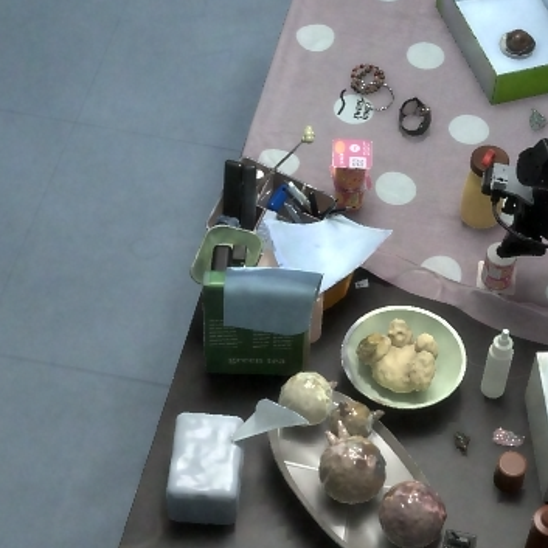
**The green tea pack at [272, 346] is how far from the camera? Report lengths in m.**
2.22m, roughly.

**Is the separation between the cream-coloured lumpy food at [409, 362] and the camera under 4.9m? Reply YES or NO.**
YES

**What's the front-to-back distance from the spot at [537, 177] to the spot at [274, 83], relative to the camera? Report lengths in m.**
Close to 0.55m.

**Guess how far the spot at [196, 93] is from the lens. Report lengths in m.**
It's about 3.26m away.

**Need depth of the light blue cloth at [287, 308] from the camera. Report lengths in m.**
Approximately 2.12m.

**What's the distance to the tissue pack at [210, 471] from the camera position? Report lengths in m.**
Maybe 2.08m.

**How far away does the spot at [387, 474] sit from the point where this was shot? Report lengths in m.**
Maybe 2.11m.

